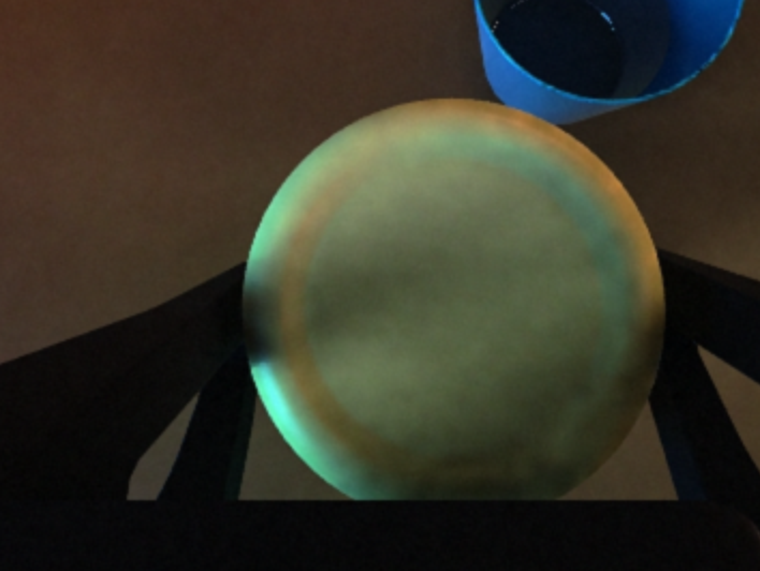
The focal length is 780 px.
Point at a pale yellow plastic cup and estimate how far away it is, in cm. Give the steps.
Pixel: (473, 329)
Edges: (242, 299), (665, 299)
Span in the image = 665 - 242 = 423 px
Actual span ≈ 5.4 cm
Depth = focal length × actual span / span in the image = 780 × 5.4 / 423 = 10.0 cm
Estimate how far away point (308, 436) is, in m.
0.10
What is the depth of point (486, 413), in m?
0.10
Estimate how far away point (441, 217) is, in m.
0.10
